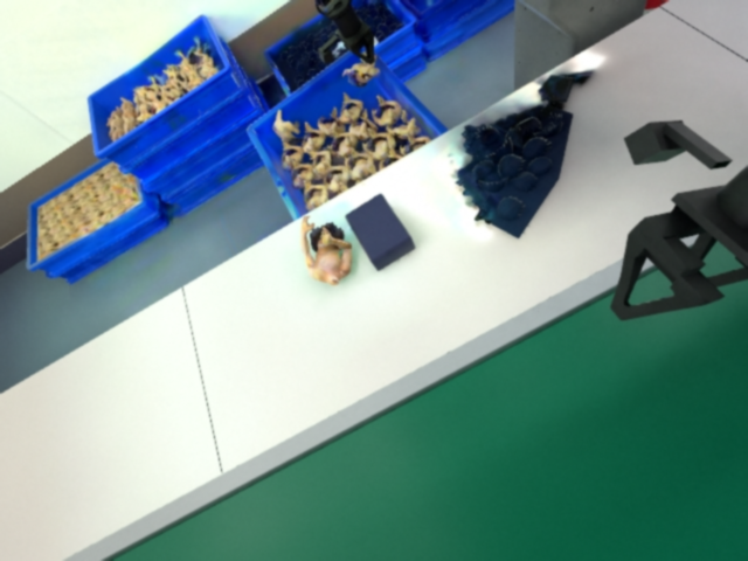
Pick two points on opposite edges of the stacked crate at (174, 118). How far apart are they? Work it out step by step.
True size: about 66.5 cm
Edge pixels: (93, 141), (226, 52)
Size in pixels = sqrt((226 - 93)^2 + (141 - 52)^2) = 160 px
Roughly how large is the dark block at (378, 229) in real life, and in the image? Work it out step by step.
True size: about 11.3 cm
Edge pixels: (362, 203), (397, 259)
Size in pixels = sqrt((397 - 362)^2 + (259 - 203)^2) = 66 px
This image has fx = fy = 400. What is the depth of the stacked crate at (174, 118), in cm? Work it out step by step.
Distance = focal length * true size / size in pixels = 400 * 66.5 / 160 = 166.2 cm
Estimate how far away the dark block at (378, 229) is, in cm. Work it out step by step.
Distance = focal length * true size / size in pixels = 400 * 11.3 / 66 = 68.5 cm
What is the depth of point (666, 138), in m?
0.31
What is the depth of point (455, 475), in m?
0.52
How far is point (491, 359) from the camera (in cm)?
55.9
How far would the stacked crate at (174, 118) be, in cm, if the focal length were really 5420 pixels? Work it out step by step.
Distance = focal length * true size / size in pixels = 5420 * 66.5 / 160 = 2252.7 cm
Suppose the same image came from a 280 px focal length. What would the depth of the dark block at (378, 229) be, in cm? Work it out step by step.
Distance = focal length * true size / size in pixels = 280 * 11.3 / 66 = 47.9 cm
